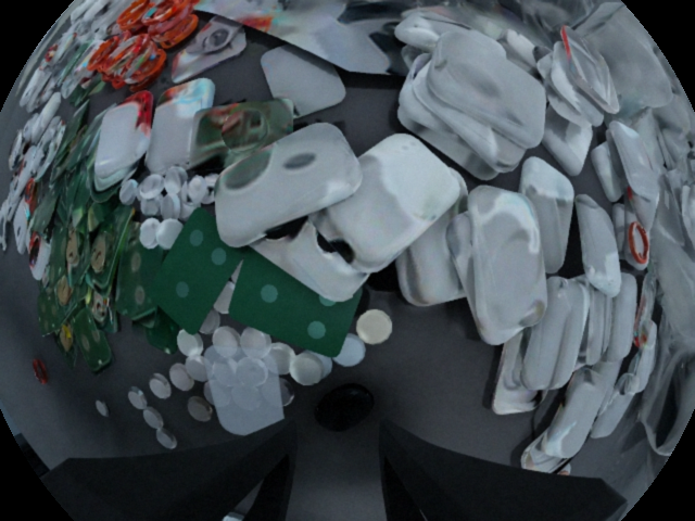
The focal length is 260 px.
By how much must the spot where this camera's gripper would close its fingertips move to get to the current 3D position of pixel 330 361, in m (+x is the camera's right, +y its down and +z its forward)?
(-0.003, -0.023, 0.016)

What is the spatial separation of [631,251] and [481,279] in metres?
0.121

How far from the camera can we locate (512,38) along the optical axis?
0.088m

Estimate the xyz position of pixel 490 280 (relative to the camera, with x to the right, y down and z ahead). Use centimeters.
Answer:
(4.6, 0.6, 7.5)

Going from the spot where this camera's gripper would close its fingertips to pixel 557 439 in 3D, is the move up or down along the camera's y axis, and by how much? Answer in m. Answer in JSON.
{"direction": "down", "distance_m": 0.032}

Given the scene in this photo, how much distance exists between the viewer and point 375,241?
0.261ft

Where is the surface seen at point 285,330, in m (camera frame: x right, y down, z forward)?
(-0.023, 0.026, 0.092)

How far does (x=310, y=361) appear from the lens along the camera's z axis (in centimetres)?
9.1

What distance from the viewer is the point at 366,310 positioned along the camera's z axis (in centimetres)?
9.6

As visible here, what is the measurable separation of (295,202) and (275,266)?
0.028m

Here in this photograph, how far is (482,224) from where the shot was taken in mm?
78

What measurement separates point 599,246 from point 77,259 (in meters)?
0.266

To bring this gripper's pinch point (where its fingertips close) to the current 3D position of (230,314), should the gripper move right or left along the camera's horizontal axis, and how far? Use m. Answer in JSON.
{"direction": "left", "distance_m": 0.042}

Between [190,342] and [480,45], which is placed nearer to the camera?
[480,45]

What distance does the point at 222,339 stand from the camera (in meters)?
0.094

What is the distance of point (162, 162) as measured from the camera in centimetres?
9.2

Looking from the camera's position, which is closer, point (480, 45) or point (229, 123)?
point (480, 45)

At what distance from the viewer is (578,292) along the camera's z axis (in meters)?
0.085

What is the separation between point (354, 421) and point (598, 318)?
126 millimetres

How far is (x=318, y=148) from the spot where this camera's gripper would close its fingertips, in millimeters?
99

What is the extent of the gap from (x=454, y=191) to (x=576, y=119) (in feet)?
0.316

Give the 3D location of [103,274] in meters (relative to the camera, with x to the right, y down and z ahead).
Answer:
(-0.118, 0.007, 0.087)

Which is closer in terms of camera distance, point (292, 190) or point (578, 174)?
point (292, 190)

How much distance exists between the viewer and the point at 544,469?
8.4 centimetres

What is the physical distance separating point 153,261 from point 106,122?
0.089m
